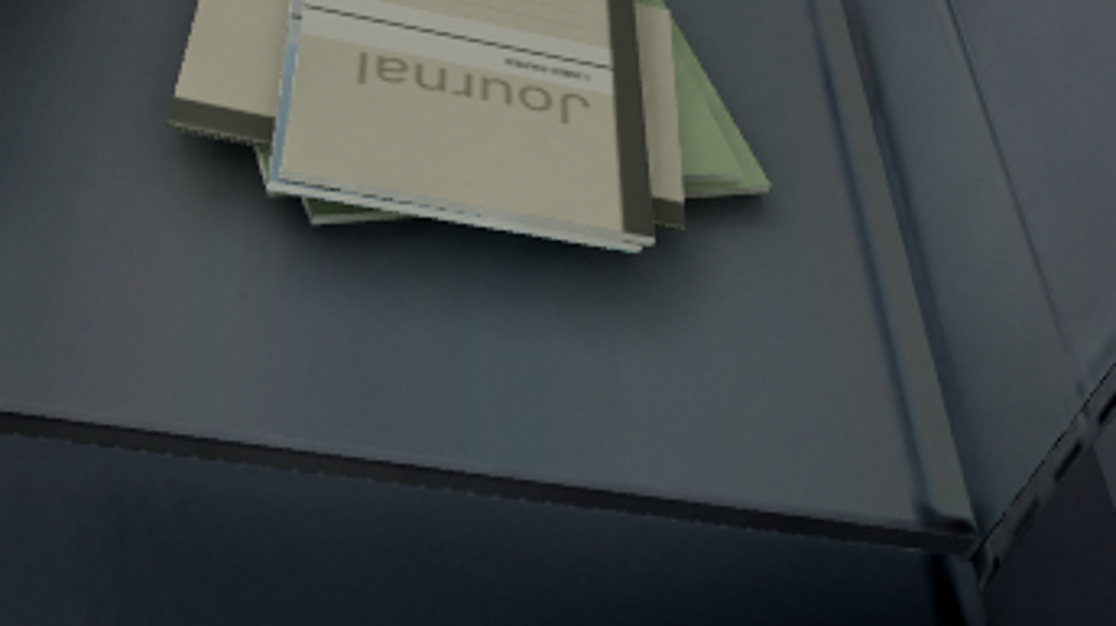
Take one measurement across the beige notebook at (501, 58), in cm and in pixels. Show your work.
True span ≈ 10.2 cm
Edge pixels: (302, 21), (642, 84)
Span in pixels = √((642 - 302)² + (84 - 21)²) = 346 px
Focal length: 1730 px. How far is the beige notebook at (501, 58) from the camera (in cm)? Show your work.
Depth = focal length · true span / span in pixels = 1730 · 10.2 / 346 = 51.0 cm
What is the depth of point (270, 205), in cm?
47.8
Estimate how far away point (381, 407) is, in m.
0.439
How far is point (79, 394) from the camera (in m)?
0.414
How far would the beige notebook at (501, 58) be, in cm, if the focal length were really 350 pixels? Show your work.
Depth = focal length · true span / span in pixels = 350 · 10.2 / 346 = 10.3 cm
